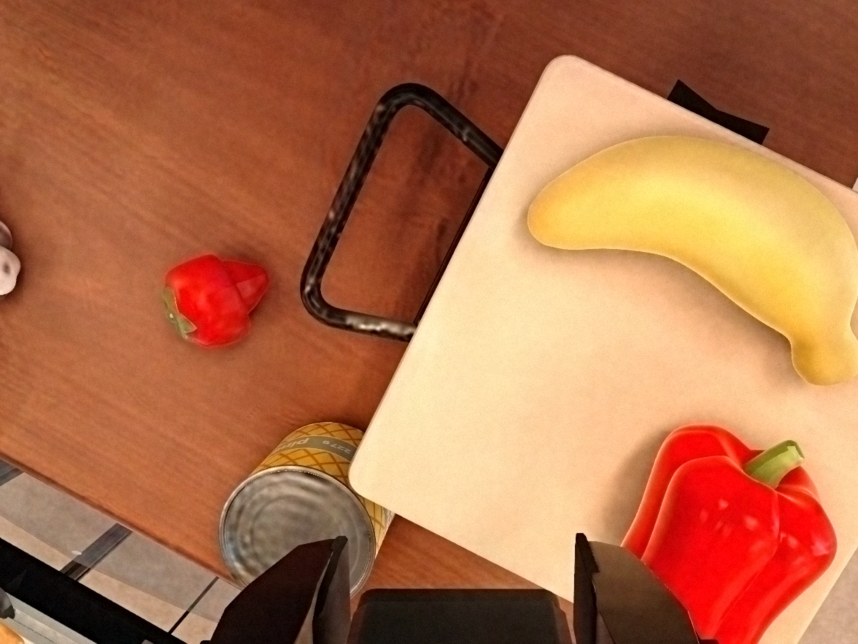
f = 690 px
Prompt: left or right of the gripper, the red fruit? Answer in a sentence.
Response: In the photo, the red fruit is found to the left of the gripper.

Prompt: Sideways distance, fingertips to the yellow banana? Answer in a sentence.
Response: In the left-right direction, the yellow banana is displaced from the claw by 2.5 inches right.

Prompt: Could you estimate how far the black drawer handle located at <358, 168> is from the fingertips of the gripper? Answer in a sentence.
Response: The distance from the fingertips to the black drawer handle located at <358, 168> is 6.1 inches.

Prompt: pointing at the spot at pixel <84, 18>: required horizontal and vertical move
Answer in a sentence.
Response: Getting the TCP in line with the spot at pixel <84, 18> takes 6.6 inches left and 6.3 inches up.

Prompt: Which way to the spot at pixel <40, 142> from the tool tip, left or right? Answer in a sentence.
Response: From the hand's current position, the spot at pixel <40, 142> is to the left.

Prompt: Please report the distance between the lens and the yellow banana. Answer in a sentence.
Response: Along the camera's viewing axis, the yellow banana is 6.6 inches out.

